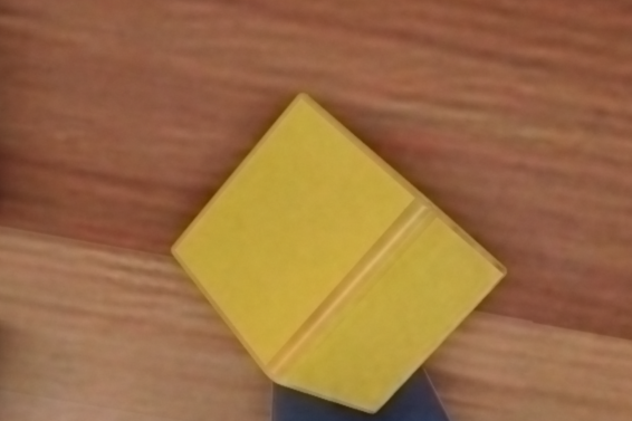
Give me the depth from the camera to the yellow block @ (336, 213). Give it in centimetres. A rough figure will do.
10

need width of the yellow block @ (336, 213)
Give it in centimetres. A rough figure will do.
4

